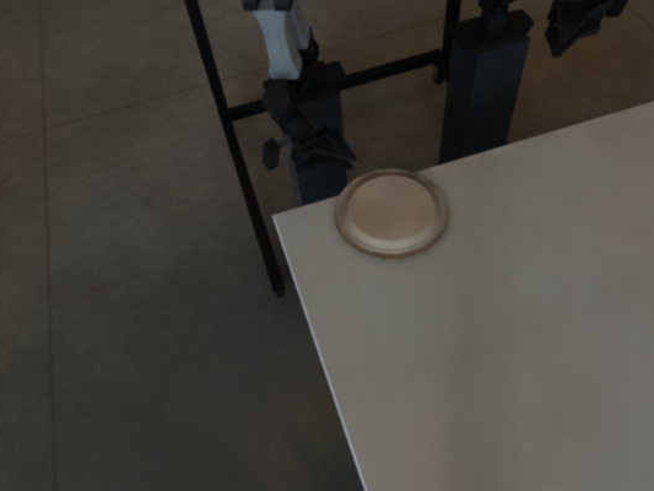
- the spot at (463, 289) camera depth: 106 cm.
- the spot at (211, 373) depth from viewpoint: 182 cm.
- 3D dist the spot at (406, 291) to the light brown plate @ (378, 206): 19 cm.
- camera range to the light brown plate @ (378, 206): 116 cm.
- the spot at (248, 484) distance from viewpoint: 161 cm.
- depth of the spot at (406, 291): 107 cm.
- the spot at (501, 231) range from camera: 113 cm.
